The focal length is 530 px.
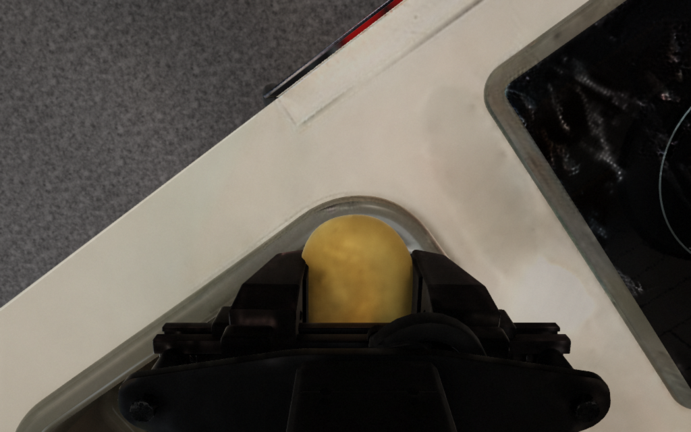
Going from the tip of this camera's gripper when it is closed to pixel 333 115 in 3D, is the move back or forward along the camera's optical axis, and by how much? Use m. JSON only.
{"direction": "forward", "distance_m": 0.050}

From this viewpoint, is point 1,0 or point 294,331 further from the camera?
point 1,0

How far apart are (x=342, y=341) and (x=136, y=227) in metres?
0.15

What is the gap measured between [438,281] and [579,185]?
122mm

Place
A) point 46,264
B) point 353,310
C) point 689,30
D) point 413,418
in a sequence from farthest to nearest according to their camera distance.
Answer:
1. point 46,264
2. point 689,30
3. point 353,310
4. point 413,418

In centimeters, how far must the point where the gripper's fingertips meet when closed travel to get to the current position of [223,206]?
8.7

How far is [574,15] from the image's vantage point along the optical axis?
0.21 m

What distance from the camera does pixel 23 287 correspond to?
0.92 metres

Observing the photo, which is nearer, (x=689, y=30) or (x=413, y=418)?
(x=413, y=418)

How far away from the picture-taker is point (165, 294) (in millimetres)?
244

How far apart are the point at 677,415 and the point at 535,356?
0.19m

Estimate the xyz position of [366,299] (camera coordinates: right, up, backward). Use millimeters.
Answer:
(6, -24, -151)

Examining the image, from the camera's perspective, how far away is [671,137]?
8.80 inches

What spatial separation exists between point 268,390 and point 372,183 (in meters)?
0.14

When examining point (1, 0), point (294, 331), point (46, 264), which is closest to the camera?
point (294, 331)

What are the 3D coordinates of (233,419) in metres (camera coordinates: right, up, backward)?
(-0.024, -0.043, -0.111)

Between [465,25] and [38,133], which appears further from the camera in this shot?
[38,133]

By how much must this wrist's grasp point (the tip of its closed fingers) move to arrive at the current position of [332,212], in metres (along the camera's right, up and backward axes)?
(-0.010, 0.024, -0.054)

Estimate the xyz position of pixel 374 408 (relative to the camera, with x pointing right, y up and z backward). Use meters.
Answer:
(0.005, -0.033, -0.092)

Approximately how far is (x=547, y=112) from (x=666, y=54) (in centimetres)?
5.2

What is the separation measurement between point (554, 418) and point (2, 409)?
26.3cm

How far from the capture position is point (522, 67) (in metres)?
0.22

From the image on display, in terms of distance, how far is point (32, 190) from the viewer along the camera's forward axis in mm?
882

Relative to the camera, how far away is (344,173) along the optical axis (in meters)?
0.23

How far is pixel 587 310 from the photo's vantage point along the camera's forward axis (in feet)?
0.81

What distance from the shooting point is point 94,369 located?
248 mm

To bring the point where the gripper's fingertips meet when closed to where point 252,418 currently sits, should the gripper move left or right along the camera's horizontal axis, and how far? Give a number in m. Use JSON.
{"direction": "left", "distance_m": 0.023}
